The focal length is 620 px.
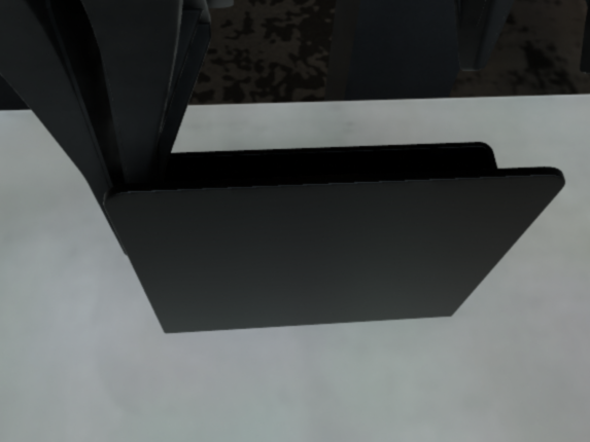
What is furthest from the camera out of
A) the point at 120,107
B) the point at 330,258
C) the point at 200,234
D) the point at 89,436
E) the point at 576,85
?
the point at 576,85

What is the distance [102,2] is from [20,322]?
0.829 ft

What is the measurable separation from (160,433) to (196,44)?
19.7 centimetres

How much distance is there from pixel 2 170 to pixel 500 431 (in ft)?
1.04

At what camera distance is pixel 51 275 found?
0.34 m

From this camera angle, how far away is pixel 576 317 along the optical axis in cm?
34.1

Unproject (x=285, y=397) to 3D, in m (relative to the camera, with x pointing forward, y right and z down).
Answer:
(0.317, -0.005, 0.090)

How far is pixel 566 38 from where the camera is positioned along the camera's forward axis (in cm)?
144.2

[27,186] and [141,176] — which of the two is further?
[27,186]

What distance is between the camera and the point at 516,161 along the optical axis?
385mm

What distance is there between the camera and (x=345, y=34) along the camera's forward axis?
2.528 ft

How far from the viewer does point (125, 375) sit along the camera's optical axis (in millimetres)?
319

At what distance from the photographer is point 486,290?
0.35 metres

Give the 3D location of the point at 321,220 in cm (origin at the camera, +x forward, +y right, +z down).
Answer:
(17.7, 0.8, 0.0)

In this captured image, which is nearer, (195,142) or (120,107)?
(120,107)

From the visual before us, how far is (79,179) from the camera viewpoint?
36.9 centimetres

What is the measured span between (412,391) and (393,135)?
6.27 inches
